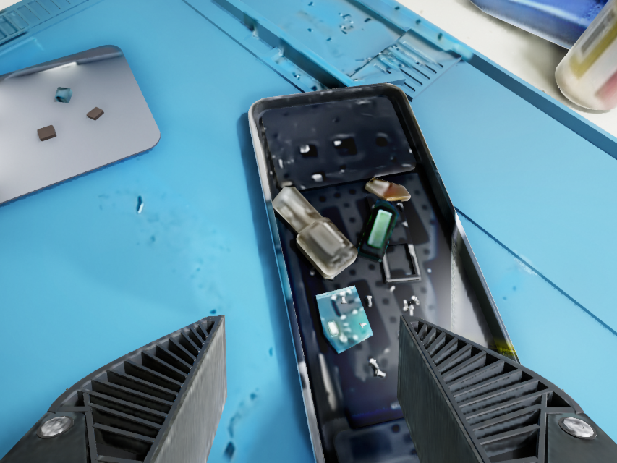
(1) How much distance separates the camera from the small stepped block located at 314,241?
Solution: 157 mm
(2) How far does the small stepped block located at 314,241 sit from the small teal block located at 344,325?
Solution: 34 mm
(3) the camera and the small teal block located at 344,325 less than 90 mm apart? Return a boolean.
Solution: False
